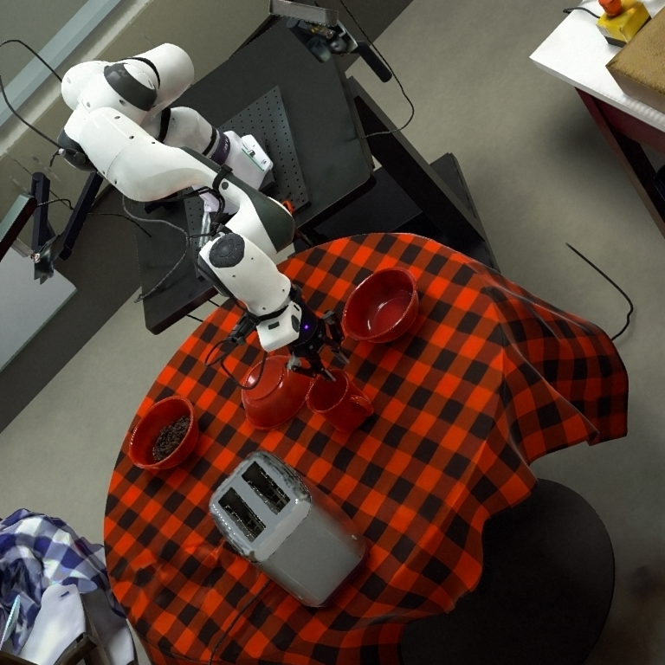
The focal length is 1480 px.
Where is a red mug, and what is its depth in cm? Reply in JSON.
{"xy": [337, 406], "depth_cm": 261.1}
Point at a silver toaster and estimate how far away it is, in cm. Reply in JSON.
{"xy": [300, 520], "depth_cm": 236.1}
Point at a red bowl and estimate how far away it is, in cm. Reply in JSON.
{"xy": [387, 312], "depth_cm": 277.8}
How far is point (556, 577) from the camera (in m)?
3.110
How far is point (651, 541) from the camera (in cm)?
306.9
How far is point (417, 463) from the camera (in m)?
2.521
